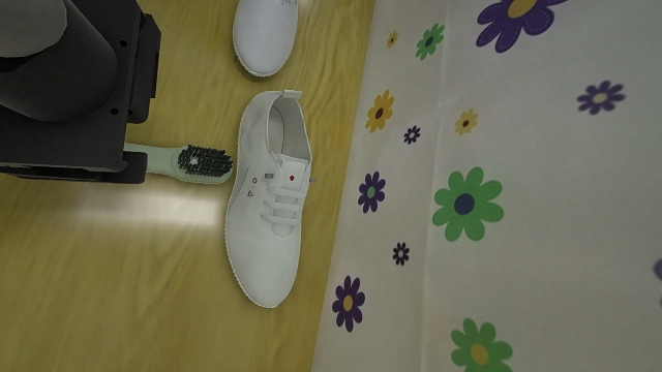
Prompt: Given the white shoe at pixel (274, 213) and pixel (77, 26), return the one farther from the camera.
Response: It would be the white shoe at pixel (274, 213).

Prompt: Between the light green shoe brush at pixel (216, 172) and pixel (110, 123), which is further from where the shot was taken?
Response: The farther one is the light green shoe brush at pixel (216, 172).

Prompt: the depth at pixel (275, 158), in millimetres?
Response: It's about 315 mm away.

